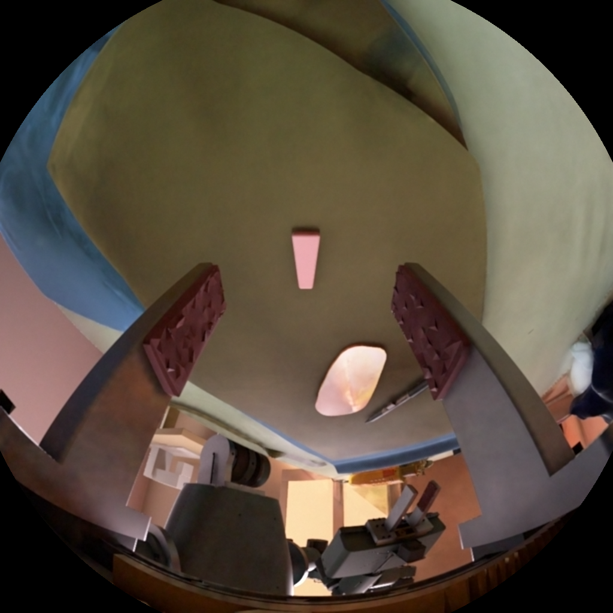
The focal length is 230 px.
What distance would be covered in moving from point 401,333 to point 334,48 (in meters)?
0.19

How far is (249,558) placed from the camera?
0.25 metres

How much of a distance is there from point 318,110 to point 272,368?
18.6 centimetres

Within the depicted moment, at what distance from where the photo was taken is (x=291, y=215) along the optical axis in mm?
107

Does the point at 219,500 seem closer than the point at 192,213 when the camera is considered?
No

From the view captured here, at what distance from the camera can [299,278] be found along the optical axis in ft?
0.42

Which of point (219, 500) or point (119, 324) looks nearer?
point (119, 324)

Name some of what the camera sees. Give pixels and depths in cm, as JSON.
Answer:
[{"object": "black pen", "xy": [421, 386], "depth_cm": 21.1}, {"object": "thin wavy brown strip", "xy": [273, 452], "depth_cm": 40.5}]

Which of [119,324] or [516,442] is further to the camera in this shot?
[119,324]

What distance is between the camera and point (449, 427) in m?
0.33

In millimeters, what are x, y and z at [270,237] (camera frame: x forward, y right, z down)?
(115, -18, -35)

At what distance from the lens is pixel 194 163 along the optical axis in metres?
0.09

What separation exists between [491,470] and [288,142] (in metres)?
0.12

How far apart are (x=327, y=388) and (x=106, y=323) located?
25.2cm

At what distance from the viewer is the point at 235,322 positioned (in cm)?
15.7

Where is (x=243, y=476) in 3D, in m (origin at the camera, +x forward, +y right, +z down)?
(0.430, -0.147, 0.396)

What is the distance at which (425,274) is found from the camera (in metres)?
0.06

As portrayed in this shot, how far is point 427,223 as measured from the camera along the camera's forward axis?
4.15 inches
